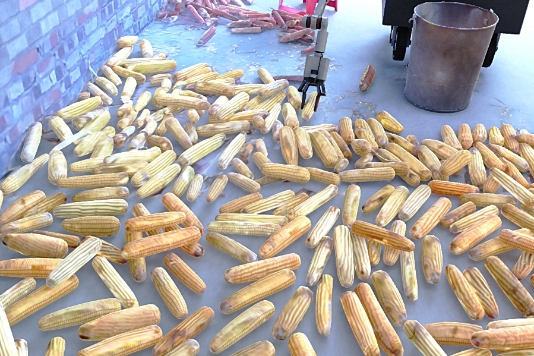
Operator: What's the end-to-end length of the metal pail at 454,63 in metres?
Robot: 0.45m
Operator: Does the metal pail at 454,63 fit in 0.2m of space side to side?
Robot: no
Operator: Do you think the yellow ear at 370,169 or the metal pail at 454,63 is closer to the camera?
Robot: the yellow ear
